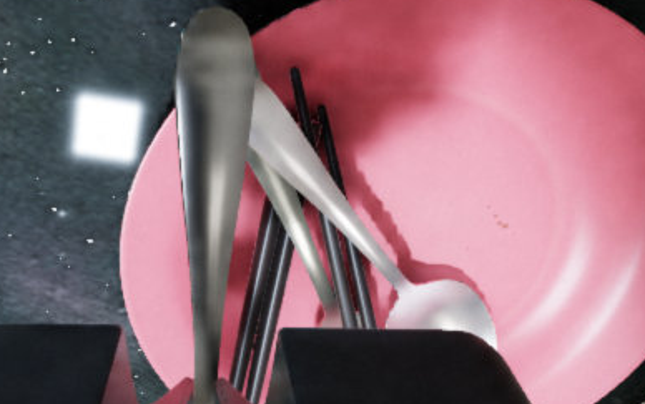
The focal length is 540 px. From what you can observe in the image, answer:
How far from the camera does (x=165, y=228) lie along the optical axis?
0.199m

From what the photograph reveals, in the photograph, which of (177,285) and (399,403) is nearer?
(399,403)

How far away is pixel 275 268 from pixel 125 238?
0.060m

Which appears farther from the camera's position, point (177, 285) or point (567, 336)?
point (567, 336)

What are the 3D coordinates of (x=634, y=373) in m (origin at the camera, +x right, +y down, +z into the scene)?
(0.141, 0.078, 0.304)

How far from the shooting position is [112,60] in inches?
7.21

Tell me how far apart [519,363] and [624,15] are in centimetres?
15.0

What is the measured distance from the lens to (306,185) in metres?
0.189

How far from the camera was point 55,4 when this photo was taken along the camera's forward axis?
17.0 centimetres

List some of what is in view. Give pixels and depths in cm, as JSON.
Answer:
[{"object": "metal utensil", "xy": [205, 107], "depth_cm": 11.1}, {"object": "metal spoon", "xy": [278, 148], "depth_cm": 17.8}, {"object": "black chopstick", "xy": [281, 268], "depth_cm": 21.5}]

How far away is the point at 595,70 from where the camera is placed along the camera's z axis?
20.1 cm

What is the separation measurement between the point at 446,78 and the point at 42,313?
0.649 feet

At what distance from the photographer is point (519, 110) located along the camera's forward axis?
0.717ft

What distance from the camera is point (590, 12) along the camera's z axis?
18.5cm

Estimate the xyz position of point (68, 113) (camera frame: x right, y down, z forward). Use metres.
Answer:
(-0.098, -0.034, 0.189)

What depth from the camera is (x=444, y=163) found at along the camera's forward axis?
0.737ft

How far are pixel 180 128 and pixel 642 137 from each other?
0.175 m
